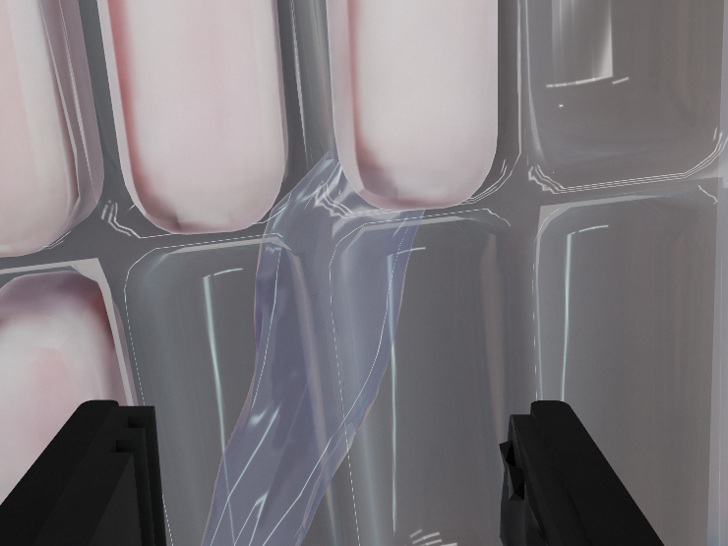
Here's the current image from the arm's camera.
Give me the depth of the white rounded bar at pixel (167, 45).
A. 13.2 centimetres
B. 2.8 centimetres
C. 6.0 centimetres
A
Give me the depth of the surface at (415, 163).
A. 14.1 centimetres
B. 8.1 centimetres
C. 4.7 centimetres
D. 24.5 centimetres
A
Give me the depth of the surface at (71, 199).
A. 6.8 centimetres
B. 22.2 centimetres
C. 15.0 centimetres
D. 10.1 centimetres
C
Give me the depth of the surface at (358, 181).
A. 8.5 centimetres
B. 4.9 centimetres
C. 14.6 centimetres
C
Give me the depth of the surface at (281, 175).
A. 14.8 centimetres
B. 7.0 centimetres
A
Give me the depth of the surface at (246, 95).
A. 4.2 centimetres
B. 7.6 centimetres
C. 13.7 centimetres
C
